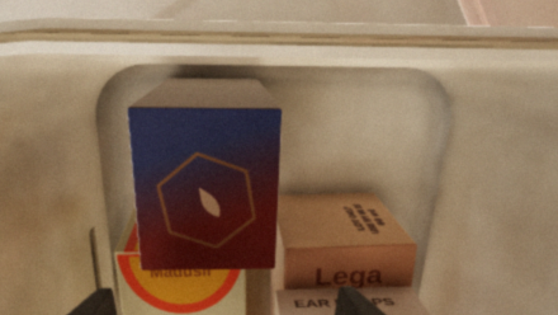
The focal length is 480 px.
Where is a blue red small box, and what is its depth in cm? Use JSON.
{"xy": [178, 144], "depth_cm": 11.7}
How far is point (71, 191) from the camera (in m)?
0.173
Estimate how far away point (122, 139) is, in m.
0.203
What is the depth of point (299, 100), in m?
0.201
